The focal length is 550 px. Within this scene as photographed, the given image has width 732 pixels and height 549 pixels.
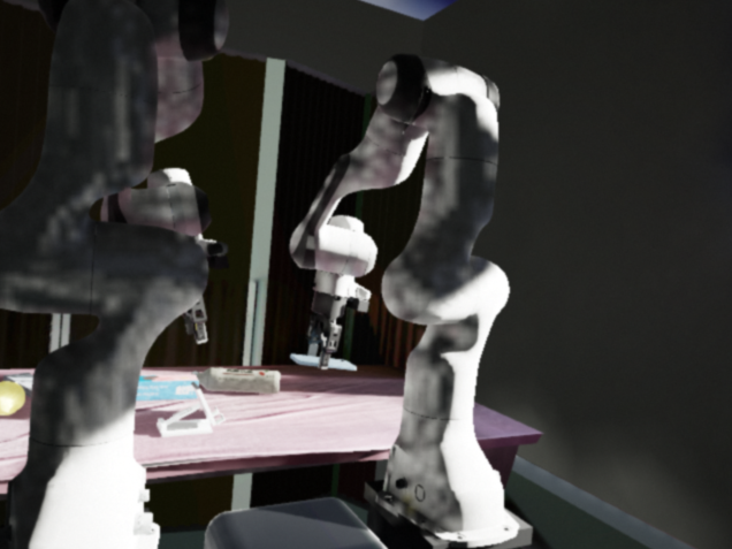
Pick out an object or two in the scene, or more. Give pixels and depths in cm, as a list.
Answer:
- white phone stand (195, 428): 112.2 cm
- white drink bottle (219, 379): 141.9 cm

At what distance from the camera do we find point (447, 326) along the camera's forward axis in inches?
34.72

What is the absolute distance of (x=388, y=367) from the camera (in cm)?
193.2

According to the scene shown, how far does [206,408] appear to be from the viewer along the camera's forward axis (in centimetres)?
112.3

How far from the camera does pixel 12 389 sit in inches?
43.81

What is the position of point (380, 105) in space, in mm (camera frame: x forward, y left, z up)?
(896, -24, 274)

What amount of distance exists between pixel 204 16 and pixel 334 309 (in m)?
0.709

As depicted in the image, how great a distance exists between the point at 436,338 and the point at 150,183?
0.613 meters

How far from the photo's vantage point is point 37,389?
60.8 cm

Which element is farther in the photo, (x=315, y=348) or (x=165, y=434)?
(x=315, y=348)

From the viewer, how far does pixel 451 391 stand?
82.3cm

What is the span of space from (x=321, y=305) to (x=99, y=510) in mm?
703

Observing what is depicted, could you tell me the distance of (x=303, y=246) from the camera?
3.648 ft

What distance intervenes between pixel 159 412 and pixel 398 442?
0.637m

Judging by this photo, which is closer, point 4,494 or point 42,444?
point 42,444

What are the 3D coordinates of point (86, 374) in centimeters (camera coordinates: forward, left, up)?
(60.3, 30.4, -10.9)

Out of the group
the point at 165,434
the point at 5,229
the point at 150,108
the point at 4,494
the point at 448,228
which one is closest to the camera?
the point at 5,229

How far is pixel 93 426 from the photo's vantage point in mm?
611
